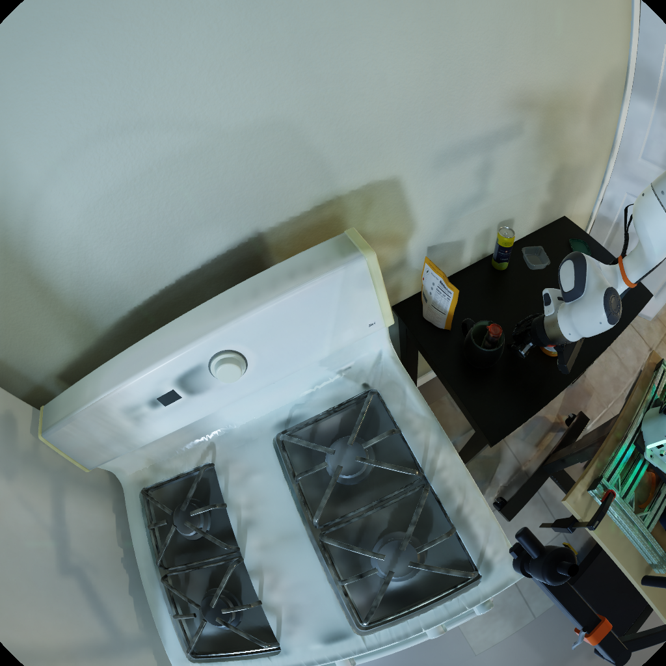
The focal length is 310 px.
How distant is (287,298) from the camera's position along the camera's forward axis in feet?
1.48

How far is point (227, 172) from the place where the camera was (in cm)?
45.4

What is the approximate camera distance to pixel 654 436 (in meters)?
0.45

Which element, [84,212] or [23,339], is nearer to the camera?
[84,212]

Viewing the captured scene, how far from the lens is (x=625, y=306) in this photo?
73.0cm

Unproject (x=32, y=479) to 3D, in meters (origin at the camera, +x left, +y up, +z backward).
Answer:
(0.628, -0.305, -0.384)

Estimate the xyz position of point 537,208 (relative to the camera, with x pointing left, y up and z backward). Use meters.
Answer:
(-0.727, 0.443, -0.887)

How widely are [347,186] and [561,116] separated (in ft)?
2.47

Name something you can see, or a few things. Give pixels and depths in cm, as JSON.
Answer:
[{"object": "yellow can", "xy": [506, 239], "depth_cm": 80.6}, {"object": "clear plastic container", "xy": [532, 261], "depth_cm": 91.0}]

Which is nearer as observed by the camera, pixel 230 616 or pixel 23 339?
pixel 230 616

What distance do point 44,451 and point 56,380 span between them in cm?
18.6

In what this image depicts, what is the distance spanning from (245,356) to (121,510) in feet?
2.01

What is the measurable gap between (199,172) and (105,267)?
0.812ft

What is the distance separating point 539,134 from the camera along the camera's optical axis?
0.63 m

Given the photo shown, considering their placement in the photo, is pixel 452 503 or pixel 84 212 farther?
pixel 452 503

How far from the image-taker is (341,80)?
1.320 feet

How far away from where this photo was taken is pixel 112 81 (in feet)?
0.84

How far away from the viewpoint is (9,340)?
0.42 m
